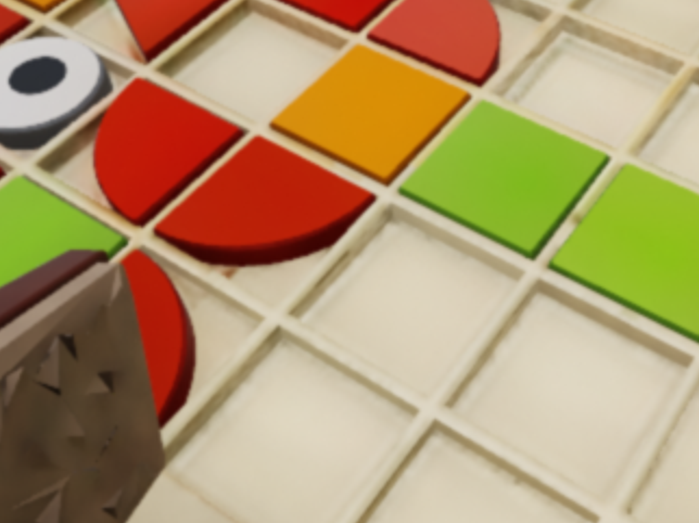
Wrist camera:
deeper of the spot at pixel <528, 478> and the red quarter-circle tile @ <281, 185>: The red quarter-circle tile @ <281, 185>
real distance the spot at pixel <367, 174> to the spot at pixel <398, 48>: 3.2 cm
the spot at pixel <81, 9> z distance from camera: 17.6 cm
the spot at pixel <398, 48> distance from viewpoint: 15.3 cm
